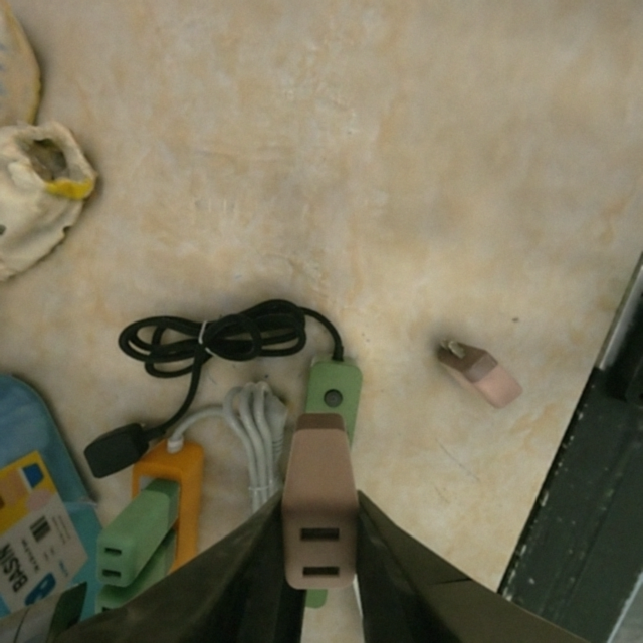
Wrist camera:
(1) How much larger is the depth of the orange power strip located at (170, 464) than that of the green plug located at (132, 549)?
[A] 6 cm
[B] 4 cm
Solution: B
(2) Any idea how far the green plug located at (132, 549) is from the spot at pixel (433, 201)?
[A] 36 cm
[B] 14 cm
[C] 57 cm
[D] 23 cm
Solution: A
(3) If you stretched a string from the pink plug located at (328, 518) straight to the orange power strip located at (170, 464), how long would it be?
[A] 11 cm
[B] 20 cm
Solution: B
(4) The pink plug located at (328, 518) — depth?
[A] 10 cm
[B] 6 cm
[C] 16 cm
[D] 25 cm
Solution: B
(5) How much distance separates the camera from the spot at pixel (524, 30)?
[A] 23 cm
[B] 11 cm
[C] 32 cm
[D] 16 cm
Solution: D
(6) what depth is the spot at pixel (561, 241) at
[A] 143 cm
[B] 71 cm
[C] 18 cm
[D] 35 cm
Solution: C
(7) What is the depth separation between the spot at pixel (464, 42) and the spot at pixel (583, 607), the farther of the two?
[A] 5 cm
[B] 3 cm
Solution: A
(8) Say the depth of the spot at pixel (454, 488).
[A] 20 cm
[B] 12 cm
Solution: A
